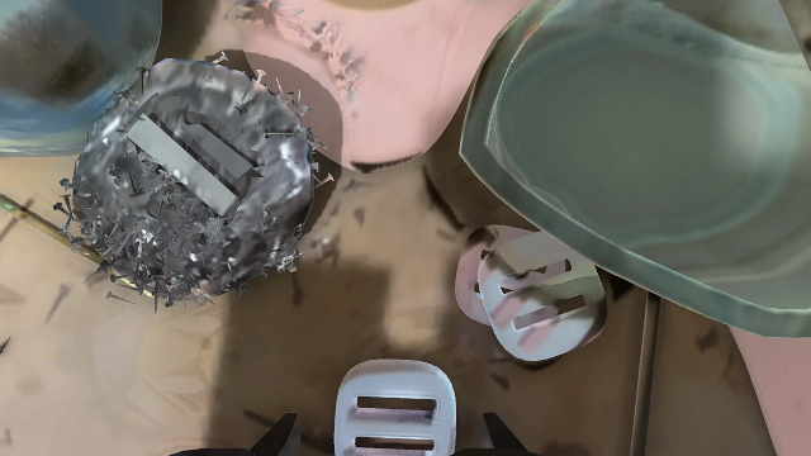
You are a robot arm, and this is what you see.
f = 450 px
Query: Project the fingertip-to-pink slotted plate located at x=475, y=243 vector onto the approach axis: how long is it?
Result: 44 mm
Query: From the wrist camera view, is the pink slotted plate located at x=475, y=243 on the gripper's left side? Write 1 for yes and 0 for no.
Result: 0
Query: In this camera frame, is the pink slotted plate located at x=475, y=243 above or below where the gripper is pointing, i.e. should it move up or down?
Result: up
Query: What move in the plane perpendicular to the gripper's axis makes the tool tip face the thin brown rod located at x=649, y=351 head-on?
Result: 94 mm to the right and 12 mm up
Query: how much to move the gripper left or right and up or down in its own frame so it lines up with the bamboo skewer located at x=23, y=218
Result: 141 mm to the left and 56 mm up
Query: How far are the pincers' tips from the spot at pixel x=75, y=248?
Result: 125 mm
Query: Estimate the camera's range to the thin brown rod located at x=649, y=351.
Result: 164 mm
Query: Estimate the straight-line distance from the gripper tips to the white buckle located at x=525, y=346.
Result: 55 mm
